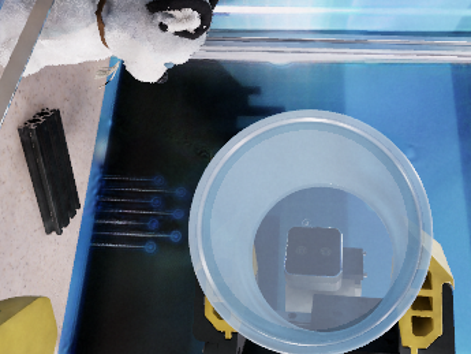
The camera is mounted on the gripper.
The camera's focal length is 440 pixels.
The blue clear cup sits 3.2cm from the gripper's fingertips.
The approach depth from the fingertips to the spot at pixel [11, 70] is about 23.2cm.
With respect to the gripper tips, the lateral displacement of the spot at pixel [11, 70] is 18.2cm left.
